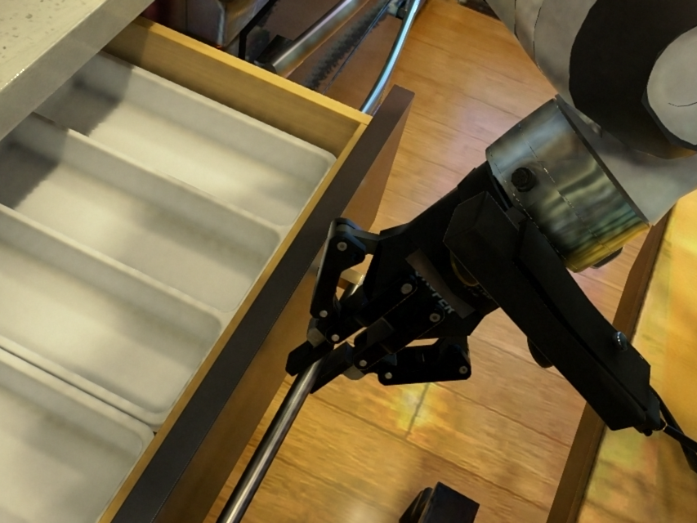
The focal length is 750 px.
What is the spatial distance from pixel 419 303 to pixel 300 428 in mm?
944

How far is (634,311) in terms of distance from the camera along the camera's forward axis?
0.498 m

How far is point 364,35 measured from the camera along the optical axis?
46.95 inches

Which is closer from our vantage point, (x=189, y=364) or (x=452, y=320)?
(x=452, y=320)

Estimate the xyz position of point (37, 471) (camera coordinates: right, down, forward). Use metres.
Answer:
(-0.207, 0.140, 0.494)

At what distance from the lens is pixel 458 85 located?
1954 mm

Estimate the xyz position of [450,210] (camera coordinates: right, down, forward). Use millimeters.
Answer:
(57, -29, 423)

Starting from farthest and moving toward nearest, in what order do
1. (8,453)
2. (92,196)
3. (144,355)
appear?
1. (92,196)
2. (144,355)
3. (8,453)

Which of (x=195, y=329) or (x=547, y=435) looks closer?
(x=195, y=329)

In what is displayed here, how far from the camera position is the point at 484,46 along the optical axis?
6.773 feet

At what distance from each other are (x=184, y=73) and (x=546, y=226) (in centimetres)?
39.6

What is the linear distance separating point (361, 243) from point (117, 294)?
22.8cm

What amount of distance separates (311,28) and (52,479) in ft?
1.663

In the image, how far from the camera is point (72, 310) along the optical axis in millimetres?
567

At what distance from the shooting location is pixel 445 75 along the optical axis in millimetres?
1967

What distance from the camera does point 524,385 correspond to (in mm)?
1481

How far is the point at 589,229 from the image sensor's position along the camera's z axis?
0.389m

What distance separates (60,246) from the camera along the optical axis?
556 mm

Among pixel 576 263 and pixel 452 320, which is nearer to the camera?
pixel 576 263

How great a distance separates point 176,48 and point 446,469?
0.957m

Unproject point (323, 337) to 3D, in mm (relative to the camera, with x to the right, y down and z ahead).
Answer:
(-15, 48, 472)

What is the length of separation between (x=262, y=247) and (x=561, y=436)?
39.59 inches

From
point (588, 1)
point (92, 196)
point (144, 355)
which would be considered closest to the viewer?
point (588, 1)
